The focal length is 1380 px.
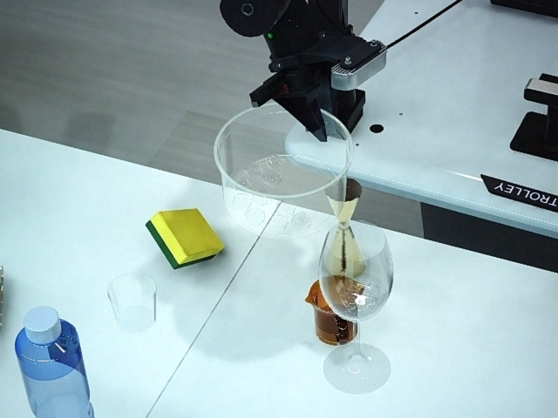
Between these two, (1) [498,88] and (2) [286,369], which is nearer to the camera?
(2) [286,369]

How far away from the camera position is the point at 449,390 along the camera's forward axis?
1.54 m

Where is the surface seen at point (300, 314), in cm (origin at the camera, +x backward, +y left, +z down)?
(-163.2, -2.5, 12.6)

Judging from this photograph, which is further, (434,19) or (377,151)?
(434,19)

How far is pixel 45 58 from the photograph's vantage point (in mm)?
3315

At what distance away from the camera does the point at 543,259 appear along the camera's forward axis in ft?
6.46

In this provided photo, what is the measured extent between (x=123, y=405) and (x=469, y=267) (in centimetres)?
45.4

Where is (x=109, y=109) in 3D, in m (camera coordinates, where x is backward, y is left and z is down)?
(-3.157, 0.389, -0.229)

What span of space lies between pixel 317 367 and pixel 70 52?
6.322 ft

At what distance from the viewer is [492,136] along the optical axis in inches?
73.28

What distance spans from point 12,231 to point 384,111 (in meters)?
0.54

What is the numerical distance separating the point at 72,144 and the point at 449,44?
126.8cm

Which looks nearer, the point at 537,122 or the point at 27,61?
the point at 537,122

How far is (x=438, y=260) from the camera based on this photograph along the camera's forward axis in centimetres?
168.9

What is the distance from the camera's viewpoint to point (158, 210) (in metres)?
1.78

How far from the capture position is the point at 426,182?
1.80m

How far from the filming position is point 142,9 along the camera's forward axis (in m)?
3.45
